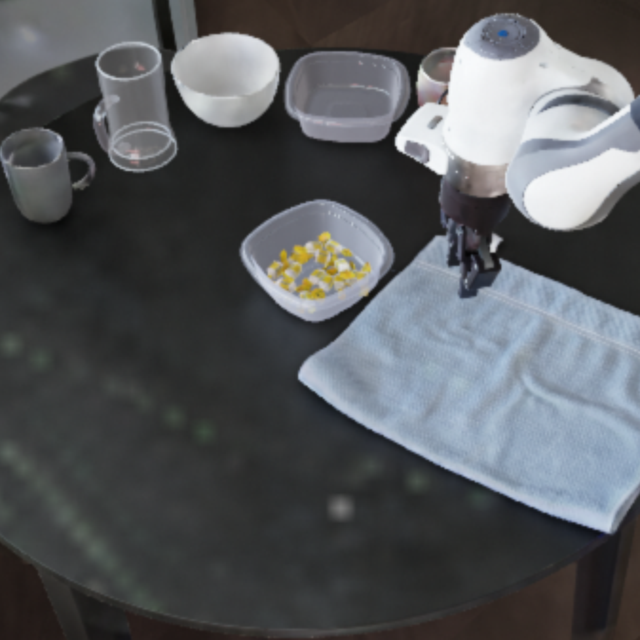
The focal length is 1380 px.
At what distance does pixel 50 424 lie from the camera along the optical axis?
1.677 m

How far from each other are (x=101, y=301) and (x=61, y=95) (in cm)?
90.8

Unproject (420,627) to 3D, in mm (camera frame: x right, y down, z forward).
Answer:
(169, 517, 2300)

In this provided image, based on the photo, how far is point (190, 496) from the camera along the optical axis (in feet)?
5.216

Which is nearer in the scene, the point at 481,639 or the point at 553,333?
the point at 553,333

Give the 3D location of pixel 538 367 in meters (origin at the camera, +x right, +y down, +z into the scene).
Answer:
(0.270, 0.059, 1.692)

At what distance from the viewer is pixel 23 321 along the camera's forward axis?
1802 millimetres

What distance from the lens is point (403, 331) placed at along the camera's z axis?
174.7cm

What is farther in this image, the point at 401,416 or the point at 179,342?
the point at 179,342

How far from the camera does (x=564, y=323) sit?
1744 mm

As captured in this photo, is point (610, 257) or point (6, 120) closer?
point (610, 257)

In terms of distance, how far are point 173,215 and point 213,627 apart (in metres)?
0.665

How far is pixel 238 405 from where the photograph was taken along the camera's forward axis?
5.522ft

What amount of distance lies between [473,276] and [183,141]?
0.727 m

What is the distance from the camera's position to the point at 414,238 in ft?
6.166

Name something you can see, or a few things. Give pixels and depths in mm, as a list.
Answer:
- white bowl (230, 92): 2113 mm
- clear glass mug (137, 147): 1978 mm
- blue towel (532, 346): 1712 mm
- grey mug (37, 160): 1937 mm
- empty clear plastic container (359, 84): 2114 mm

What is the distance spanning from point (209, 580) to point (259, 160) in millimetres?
719

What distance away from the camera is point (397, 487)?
158.3 centimetres
